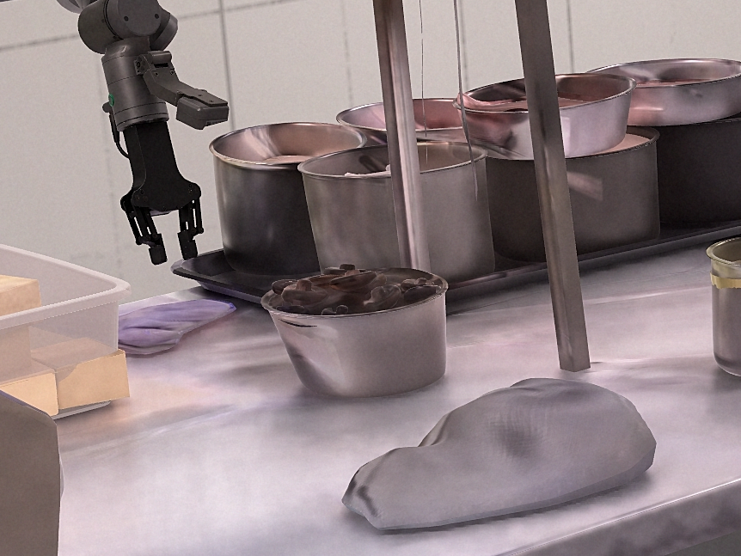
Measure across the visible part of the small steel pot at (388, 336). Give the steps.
Physical size ≈ 15.0 cm
Edges: (285, 347), (445, 331)
Size in pixels = √((445 − 285)² + (347 − 331)²) = 161 px
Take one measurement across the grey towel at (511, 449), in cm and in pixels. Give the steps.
Physical size ≈ 25.5 cm
Edges: (342, 498), (639, 413)
Size in pixels = √((639 − 342)² + (498 − 413)²) = 309 px
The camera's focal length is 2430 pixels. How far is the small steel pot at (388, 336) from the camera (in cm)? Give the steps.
Depth = focal length × physical size / size in pixels = 2430 × 15.0 / 161 = 226.4 cm
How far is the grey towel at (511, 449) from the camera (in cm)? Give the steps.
Depth = focal length × physical size / size in pixels = 2430 × 25.5 / 309 = 200.5 cm
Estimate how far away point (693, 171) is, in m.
2.750
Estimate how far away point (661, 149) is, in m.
2.761
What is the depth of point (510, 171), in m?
2.637
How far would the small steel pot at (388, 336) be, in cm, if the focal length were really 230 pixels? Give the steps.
Depth = focal length × physical size / size in pixels = 230 × 15.0 / 161 = 21.4 cm
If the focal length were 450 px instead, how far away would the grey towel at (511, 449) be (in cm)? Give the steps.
Depth = focal length × physical size / size in pixels = 450 × 25.5 / 309 = 37.1 cm
